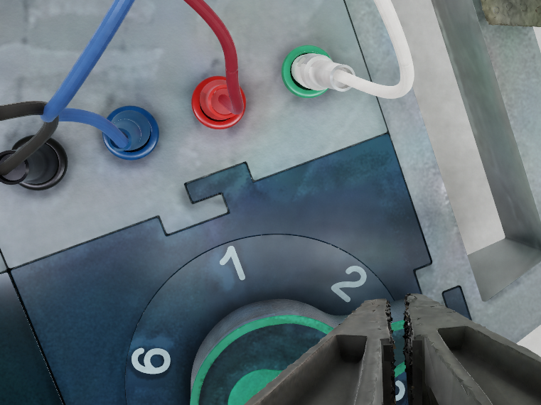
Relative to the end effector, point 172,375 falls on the left.
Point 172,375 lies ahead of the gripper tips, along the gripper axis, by 0.05 m.
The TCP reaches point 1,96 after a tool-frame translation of 0.09 m left, 0.02 m up and 0.07 m forward.
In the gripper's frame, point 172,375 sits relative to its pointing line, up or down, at 0.05 m down.
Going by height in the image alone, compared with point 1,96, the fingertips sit lower.
